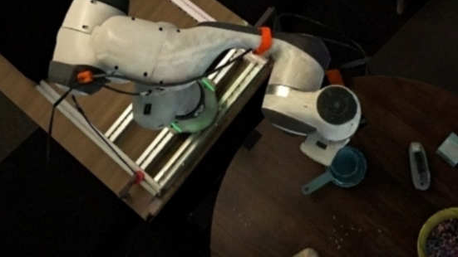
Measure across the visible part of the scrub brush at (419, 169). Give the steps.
True size ≈ 10.5 cm
Edges: (416, 142), (422, 189)
Size in the image = √((422 - 416)² + (189 - 142)²) = 47 px
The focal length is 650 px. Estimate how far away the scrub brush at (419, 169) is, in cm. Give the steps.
Depth = focal length · true size / size in the image = 650 · 10.5 / 47 = 145.2 cm
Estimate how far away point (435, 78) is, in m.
2.24
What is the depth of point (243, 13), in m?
2.85
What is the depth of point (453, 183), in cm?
145.9
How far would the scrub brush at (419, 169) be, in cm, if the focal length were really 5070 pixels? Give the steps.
Depth = focal length · true size / size in the image = 5070 · 10.5 / 47 = 1132.7 cm
